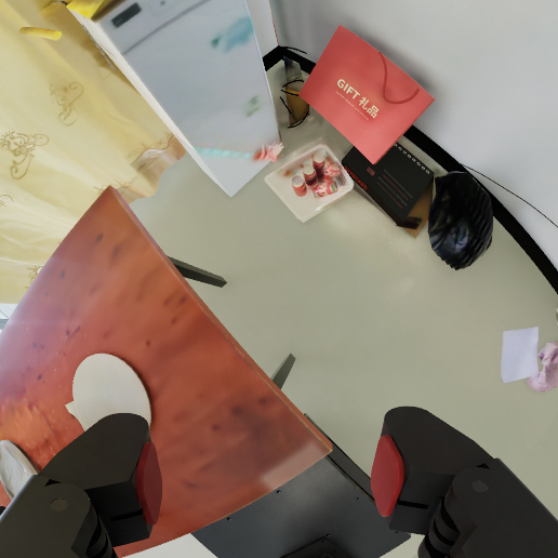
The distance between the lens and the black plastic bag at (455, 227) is 93.2 cm.
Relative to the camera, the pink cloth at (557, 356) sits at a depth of 92.4 cm.
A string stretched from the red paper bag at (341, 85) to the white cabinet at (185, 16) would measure 62.7 cm.
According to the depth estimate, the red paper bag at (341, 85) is 88.9 cm from the camera.
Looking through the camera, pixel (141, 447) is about 9.8 cm away.
